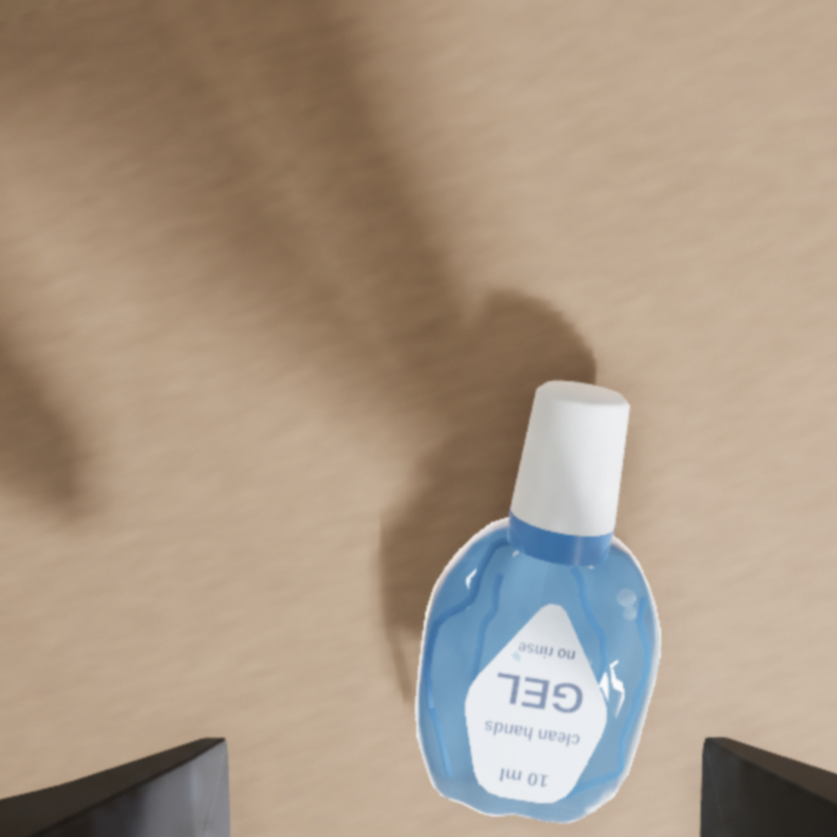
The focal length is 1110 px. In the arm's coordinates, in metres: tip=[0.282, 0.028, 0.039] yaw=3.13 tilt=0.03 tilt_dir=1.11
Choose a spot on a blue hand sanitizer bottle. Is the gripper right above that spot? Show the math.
Blue hand sanitizer bottle: pixel (553, 746)
Where the gripper would land: (466, 724)
Gap right in the picture ≈ 0.011 m
Gap up in the picture ≈ -0.002 m
Picture right, in the arm's axes = (cos(yaw), sin(yaw)) = (cos(3.13), sin(3.13)) = (-1.000, 0.012)
Picture up, in the arm's axes = (-sin(yaw), cos(yaw)) = (-0.012, -1.000)
Move = gap right × picture right + gap up × picture up = 0.011 × (-1.000, 0.012) + (-0.002) × (-0.012, -1.000) = (-0.011, 0.002) m
Goal = tip + move = (0.282, 0.028) + (-0.011, 0.002) = (0.271, 0.030) m
Distance to move = √((-0.011)² + 0.002²) = 0.011 m
Lined up (within 0.02 m)? 0.011 < 0.02, so yes
